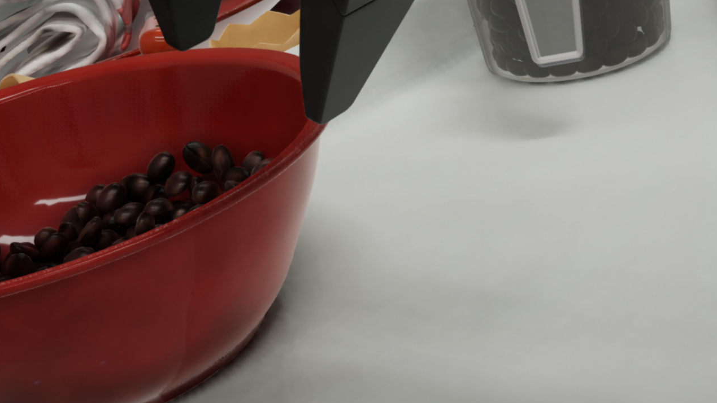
Of point <131, 54> and point <481, 171>, nearest the camera position is point <481, 171>.
Of point <435, 371> and point <66, 110>, nearest the camera position is point <435, 371>.
Of point <270, 292> and point <709, 381>, nearest the camera position is point <709, 381>.
The depth of point <290, 83> is 399 mm.
